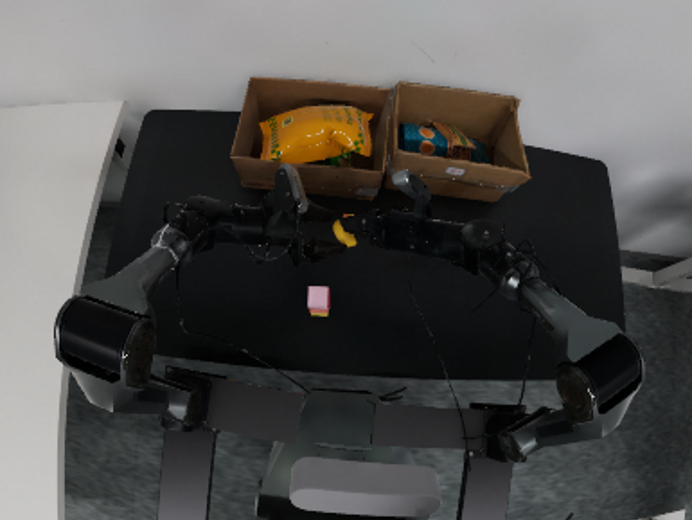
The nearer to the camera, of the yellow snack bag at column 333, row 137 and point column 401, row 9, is point column 401, row 9.
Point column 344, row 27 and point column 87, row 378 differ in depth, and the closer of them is point column 87, row 378.
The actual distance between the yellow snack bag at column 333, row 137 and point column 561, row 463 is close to 1.61 m.
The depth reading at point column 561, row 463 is 1.55 m.
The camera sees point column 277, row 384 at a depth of 1.57 m.
